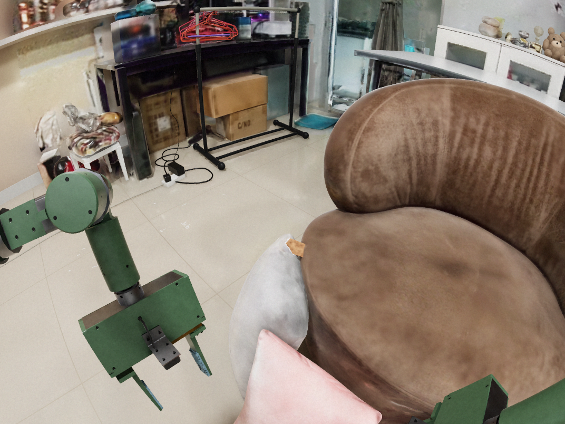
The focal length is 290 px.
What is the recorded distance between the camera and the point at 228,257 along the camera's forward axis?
3.827ft

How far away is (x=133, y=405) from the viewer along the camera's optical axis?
65.4 centimetres

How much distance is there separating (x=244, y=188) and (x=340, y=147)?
38.24 inches

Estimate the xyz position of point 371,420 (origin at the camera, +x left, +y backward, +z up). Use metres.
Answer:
(-0.137, -0.371, -0.337)

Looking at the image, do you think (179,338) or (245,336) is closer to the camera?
(179,338)

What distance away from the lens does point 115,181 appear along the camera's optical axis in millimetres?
1652

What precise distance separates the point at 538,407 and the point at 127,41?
187.0 centimetres

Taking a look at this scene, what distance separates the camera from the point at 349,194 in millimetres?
708

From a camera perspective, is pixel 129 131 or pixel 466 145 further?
pixel 129 131

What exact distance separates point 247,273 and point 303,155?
104.0 centimetres

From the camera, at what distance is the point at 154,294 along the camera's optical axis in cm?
31.9

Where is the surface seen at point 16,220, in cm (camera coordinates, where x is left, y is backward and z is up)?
(27.0, -21.0, -1.0)

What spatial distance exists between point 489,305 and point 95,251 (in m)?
0.659

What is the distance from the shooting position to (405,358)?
16.38 inches

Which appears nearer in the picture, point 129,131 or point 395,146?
point 395,146

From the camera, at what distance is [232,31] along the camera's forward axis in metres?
1.515

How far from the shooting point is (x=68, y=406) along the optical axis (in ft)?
1.972
